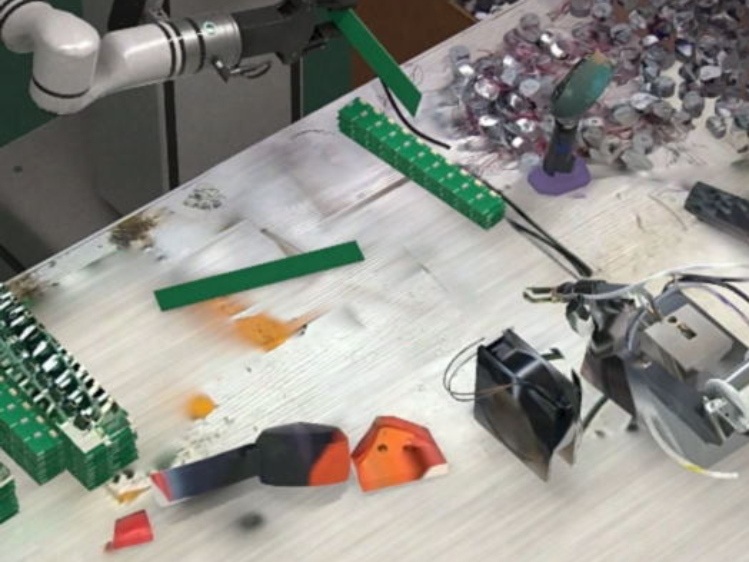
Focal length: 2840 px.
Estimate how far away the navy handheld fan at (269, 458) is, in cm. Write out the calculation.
True size: about 19.4 cm
Edge pixels: (153, 474), (350, 448)
Size in the image = sqrt((350 - 153)^2 + (474 - 448)^2) = 199 px
Distance from the camera = focal length * true size / size in the image = 2840 * 19.4 / 199 = 276.9 cm
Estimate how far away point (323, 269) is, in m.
3.01
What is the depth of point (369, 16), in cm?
365.2
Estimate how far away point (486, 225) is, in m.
3.06
